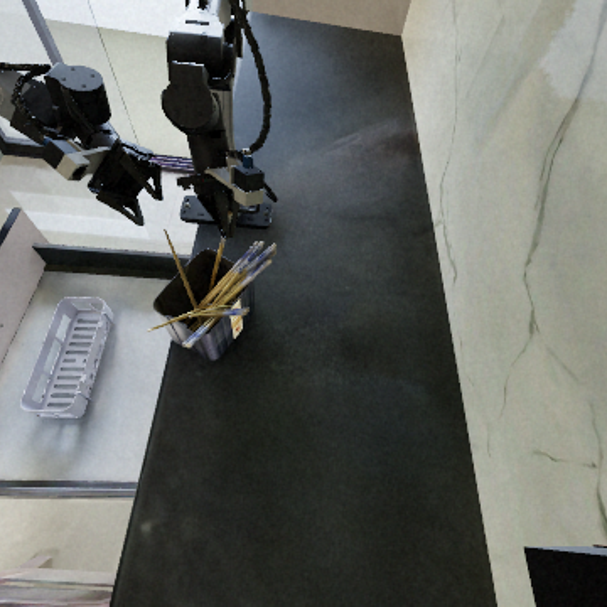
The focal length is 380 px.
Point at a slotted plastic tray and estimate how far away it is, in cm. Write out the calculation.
Pixel: (78, 403)
Endpoints: (49, 417), (95, 298)
Span in pixels = √((95 − 49)² + (417 − 298)²) = 128 px
Actual span ≈ 27.0 cm
Distance from the camera = focal length × actual span / span in pixels = 380 × 27.0 / 128 = 80.2 cm
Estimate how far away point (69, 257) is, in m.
0.946
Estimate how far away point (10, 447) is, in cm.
76.4
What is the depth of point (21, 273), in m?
0.882
